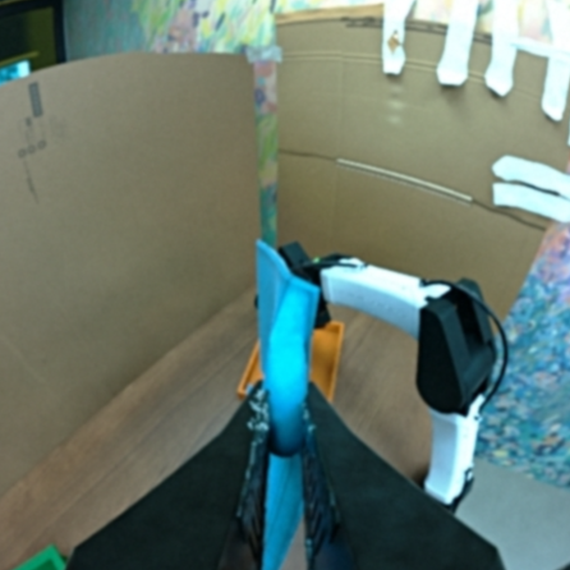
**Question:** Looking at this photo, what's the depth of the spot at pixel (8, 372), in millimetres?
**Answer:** ~394 mm.

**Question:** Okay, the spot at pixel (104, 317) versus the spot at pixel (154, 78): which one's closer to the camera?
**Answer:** The spot at pixel (154, 78).

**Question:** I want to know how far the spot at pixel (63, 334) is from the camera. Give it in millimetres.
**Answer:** ~494 mm.

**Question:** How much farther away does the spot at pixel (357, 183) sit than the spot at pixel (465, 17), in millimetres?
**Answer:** ~400 mm.

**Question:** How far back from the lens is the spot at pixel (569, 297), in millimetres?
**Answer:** ~590 mm.

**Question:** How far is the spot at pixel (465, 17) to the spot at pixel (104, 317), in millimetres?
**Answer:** ~1031 mm.

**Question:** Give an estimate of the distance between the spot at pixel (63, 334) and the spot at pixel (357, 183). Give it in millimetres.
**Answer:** ~802 mm.

